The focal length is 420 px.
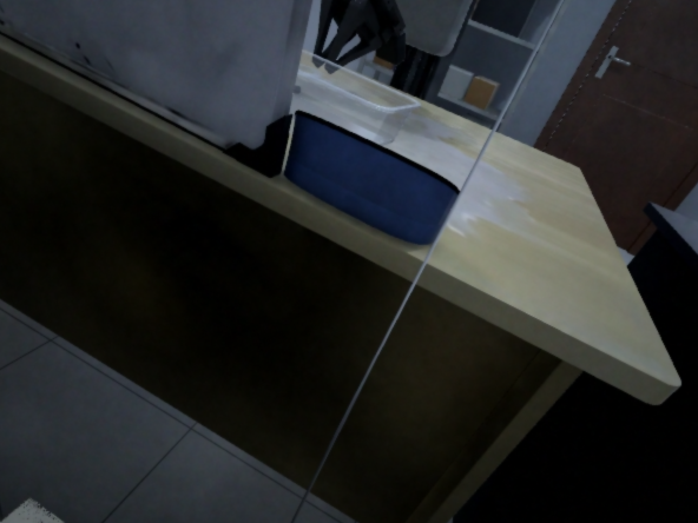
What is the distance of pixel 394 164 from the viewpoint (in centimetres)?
26.0

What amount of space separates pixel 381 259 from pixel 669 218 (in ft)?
1.900

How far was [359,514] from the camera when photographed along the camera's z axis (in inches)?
20.96

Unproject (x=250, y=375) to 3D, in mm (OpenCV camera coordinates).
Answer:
(-117, 135, 502)

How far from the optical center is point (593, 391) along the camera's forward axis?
627 millimetres

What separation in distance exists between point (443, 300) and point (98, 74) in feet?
1.089

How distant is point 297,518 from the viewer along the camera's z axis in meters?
0.834

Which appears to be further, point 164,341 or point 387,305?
point 164,341

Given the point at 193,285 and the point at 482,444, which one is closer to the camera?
the point at 482,444

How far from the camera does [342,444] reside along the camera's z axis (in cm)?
49.1

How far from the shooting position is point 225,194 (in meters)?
0.409

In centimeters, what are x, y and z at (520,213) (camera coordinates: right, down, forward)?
(17.1, -4.8, 41.7)

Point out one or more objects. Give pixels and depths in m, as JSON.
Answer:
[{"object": "whiteboard eraser", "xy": [350, 187], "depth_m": 0.278}]

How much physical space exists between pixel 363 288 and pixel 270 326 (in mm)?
127

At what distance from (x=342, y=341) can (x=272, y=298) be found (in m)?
0.085

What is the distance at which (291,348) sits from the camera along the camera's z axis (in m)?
0.458

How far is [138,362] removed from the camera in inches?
22.79

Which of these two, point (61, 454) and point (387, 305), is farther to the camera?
point (61, 454)
